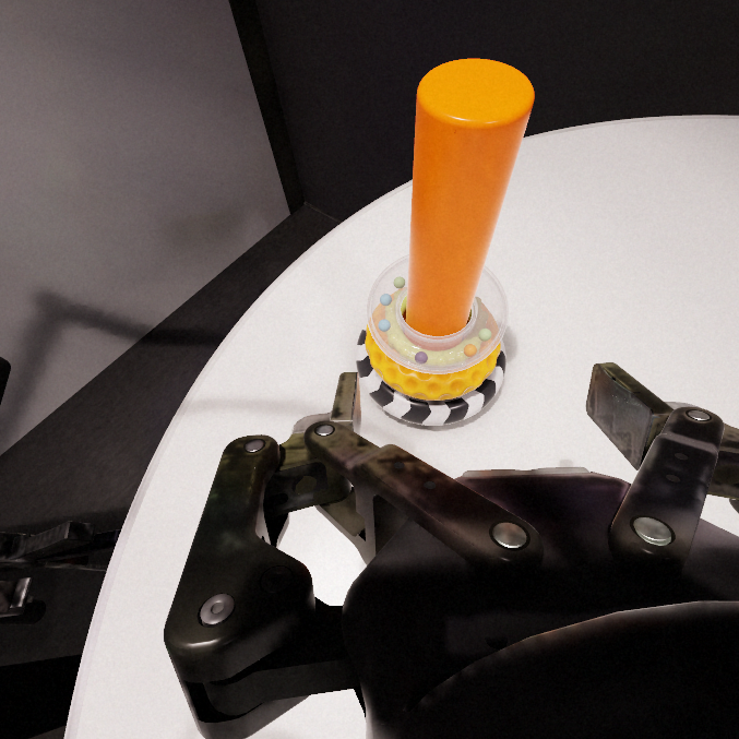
(1) The orange rod at pixel (x=489, y=95) and the clear ring at pixel (x=388, y=320): distance? Don't use digits.
Solution: One hundred nineteen millimetres
(2) The surface at (x=279, y=207) and the surface at (x=636, y=300): distance? Don't use digits.
Solution: One thousand eight hundred sixty millimetres
(3) The surface at (x=158, y=380) and the surface at (x=121, y=181): distance? Don't use digits.
Solution: Six hundred eighty-eight millimetres
